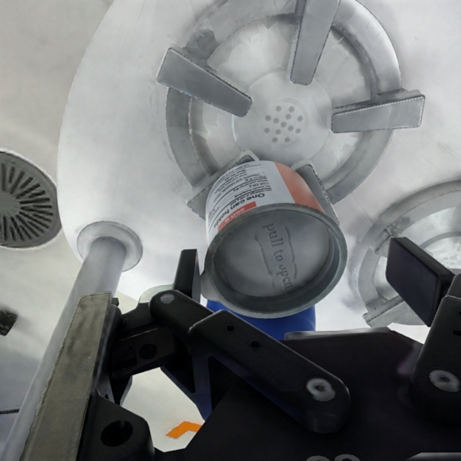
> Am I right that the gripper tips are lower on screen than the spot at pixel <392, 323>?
No.
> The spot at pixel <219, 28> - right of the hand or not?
no
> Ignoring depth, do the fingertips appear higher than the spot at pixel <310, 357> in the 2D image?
Yes.
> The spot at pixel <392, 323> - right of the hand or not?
yes
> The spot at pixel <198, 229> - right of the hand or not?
no
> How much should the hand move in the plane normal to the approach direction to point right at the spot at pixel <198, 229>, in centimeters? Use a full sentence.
The alignment correction needed for the spot at pixel <198, 229> in gripper coordinates is 4.8 cm left and 1.9 cm down.
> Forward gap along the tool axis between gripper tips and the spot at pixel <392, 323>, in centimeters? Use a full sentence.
The forward offset of the spot at pixel <392, 323> from the gripper's fingertips along the approach axis is 10.1 cm.
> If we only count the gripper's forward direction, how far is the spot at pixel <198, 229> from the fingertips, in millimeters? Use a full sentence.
Along the tool axis, the spot at pixel <198, 229> sits beyond the tool tip by 76 mm.
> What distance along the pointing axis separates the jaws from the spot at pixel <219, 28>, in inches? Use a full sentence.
Projected onto the approach axis, the distance from the fingertips to the spot at pixel <219, 28> comes to 1.6 in.
